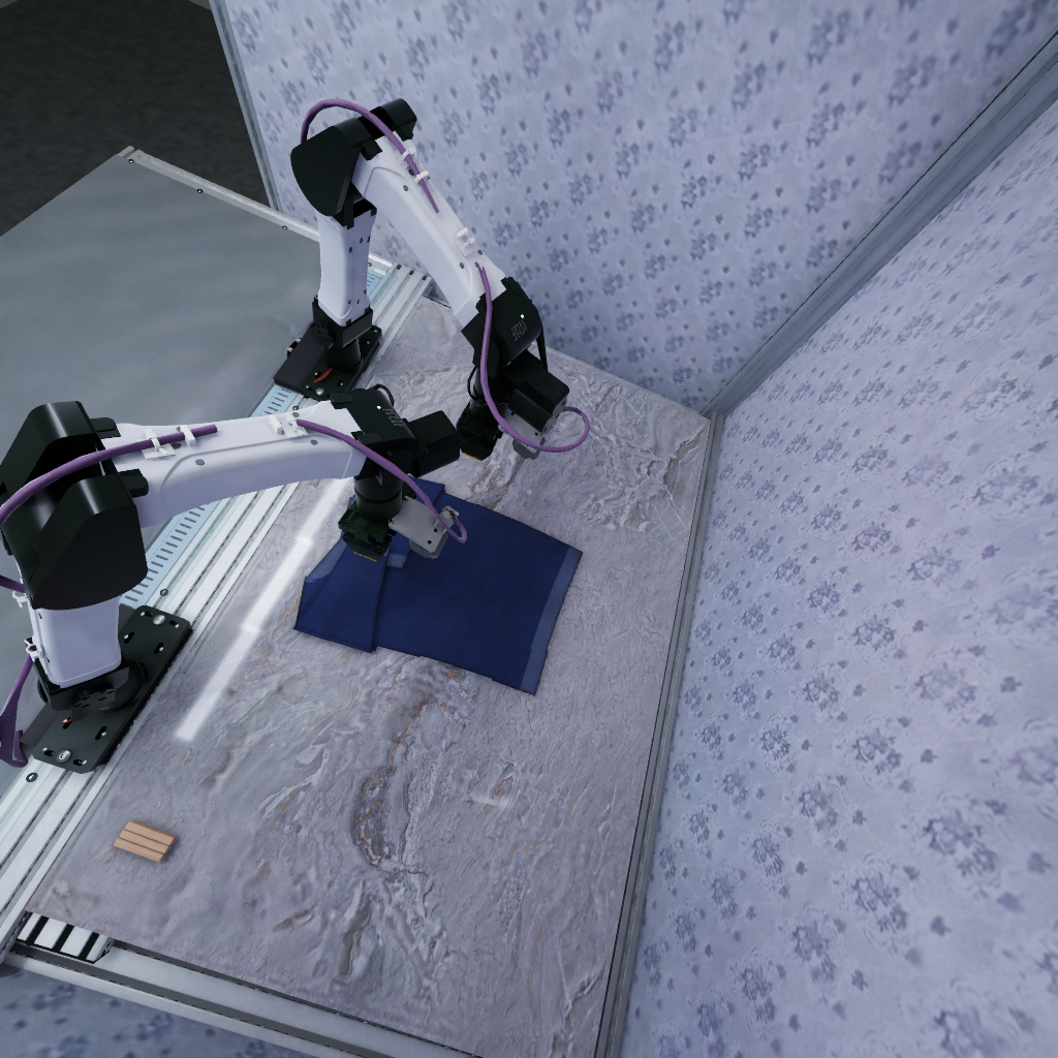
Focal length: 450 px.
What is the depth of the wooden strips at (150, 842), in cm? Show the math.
Real size ~ 5.9 cm
Opposite edges: (121, 832), (169, 849)
Size in the image = sqrt((169 - 121)**2 + (849 - 832)**2) = 51 px
Distance = focal length * real size / size in the image = 450 * 5.9 / 51 = 52.1 cm
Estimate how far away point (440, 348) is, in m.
0.929
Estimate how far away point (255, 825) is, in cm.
57.9
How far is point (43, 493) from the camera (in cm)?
31.7
